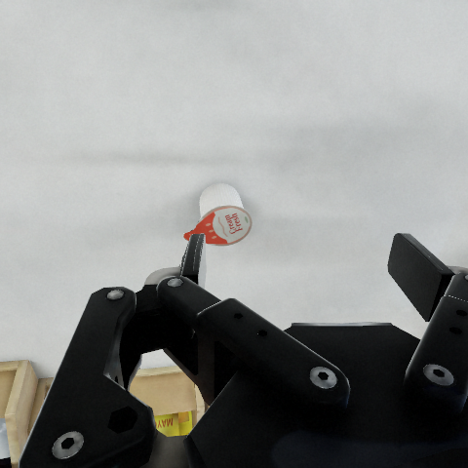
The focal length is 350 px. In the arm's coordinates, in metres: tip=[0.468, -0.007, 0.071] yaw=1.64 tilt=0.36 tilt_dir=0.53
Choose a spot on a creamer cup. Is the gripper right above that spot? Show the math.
Creamer cup: pixel (228, 222)
Where the gripper would land: (260, 159)
Offset right in the image ≈ -0.026 m
Offset up in the image ≈ -0.026 m
Image right, in the arm's axes = (cos(yaw), sin(yaw)) = (cos(1.64), sin(1.64)) = (-0.069, 0.998)
Image up, in the arm's axes = (-sin(yaw), cos(yaw)) = (-0.998, -0.069)
Move = offset right × image right + offset up × image up = -0.026 × (-0.069, 0.998) + (-0.026) × (-0.998, -0.069) = (0.028, -0.024) m
New position = tip + move = (0.468, -0.007) + (0.028, -0.024) = (0.496, -0.031) m
Length of the move = √(0.028² + (-0.024)²) = 0.037 m
Lined up (within 0.02 m)? 0.037 ≥ 0.02, so no
